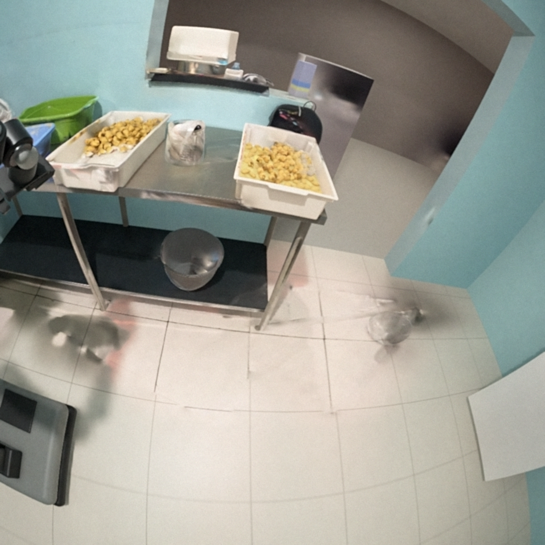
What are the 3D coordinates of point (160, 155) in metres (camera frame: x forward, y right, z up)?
(0.875, -0.412, 0.432)

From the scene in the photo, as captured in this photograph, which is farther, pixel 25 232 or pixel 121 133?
pixel 25 232

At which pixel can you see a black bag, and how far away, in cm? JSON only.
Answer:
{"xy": [288, 118], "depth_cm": 101.4}

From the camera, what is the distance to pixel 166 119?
882 millimetres

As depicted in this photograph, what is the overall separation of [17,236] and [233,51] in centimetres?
173.2

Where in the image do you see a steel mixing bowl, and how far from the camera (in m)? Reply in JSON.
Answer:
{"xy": [191, 264], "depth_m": 1.430}

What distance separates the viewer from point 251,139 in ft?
3.436

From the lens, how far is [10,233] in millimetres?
1205

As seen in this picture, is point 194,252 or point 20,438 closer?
point 20,438

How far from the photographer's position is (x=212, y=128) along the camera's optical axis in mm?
1133

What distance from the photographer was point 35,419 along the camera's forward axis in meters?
0.687

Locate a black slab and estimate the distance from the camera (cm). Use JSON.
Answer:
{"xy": [186, 79], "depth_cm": 94.6}

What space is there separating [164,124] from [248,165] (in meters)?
0.439

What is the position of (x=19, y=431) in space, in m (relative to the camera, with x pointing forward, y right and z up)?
(0.620, -1.036, -0.654)

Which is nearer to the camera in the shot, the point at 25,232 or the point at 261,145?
the point at 261,145

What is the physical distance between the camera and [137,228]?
59.51 inches

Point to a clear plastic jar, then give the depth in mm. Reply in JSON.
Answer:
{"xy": [190, 147], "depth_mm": 800}

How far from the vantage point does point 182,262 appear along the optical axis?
1415 mm

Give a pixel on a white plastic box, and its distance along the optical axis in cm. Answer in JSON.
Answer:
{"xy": [213, 42], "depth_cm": 82.9}

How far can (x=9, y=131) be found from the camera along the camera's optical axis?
20.4cm

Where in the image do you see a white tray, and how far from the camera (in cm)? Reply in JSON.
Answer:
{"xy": [67, 171], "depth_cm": 61.0}

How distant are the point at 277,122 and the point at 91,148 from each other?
76.4 centimetres

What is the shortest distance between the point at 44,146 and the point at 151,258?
2.737 ft
